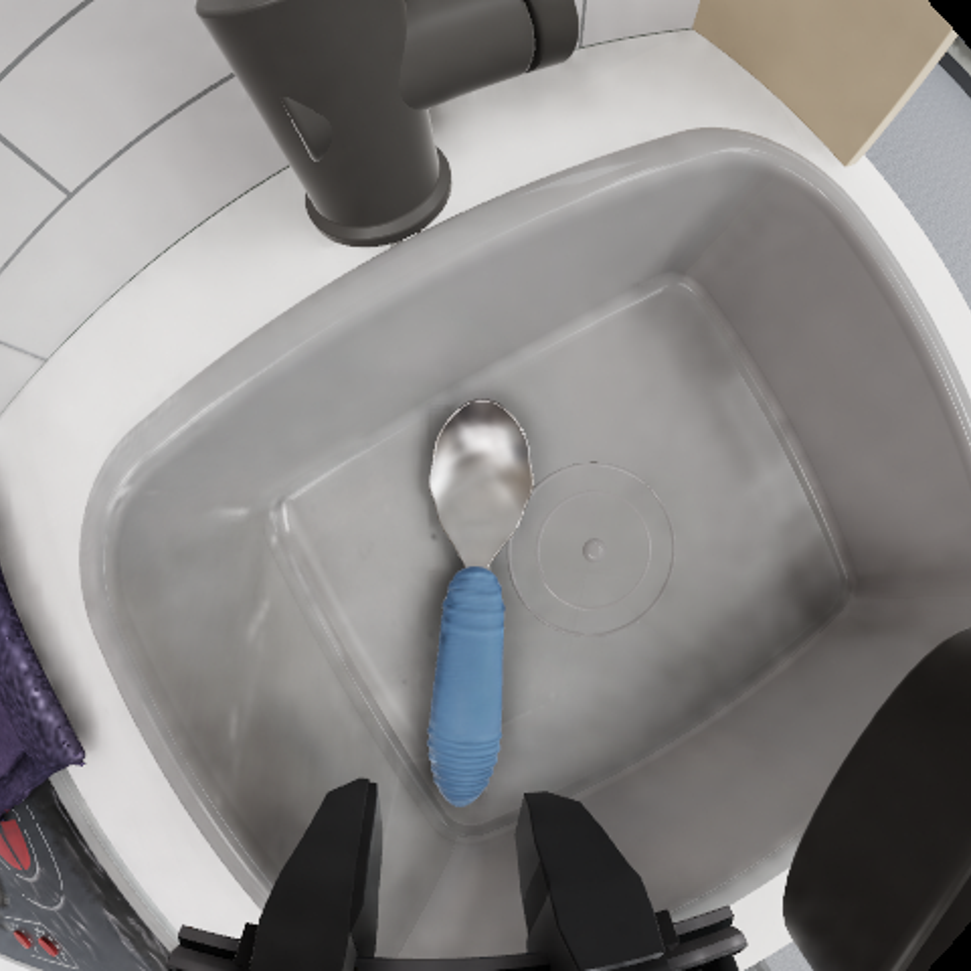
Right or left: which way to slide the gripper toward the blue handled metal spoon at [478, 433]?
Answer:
Going by the photo, right.
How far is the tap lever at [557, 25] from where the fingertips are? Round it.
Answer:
I'd put it at 16cm.
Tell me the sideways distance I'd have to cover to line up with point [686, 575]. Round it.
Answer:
8cm to the right, approximately.
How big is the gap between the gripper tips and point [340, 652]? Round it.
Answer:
Something like 8cm.
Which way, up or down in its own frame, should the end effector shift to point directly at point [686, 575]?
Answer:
Shift up.
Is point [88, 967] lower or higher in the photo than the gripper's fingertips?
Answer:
In the photo, point [88, 967] appears lower than the gripper's fingertips.
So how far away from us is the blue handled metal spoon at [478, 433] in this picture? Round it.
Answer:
15cm.
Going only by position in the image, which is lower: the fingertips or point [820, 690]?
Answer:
The fingertips are lower in the image.
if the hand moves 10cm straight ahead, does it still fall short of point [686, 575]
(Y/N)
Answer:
N
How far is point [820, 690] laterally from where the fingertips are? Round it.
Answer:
Probably 12cm to the right.
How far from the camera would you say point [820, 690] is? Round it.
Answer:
It's roughly 11cm from the lens.
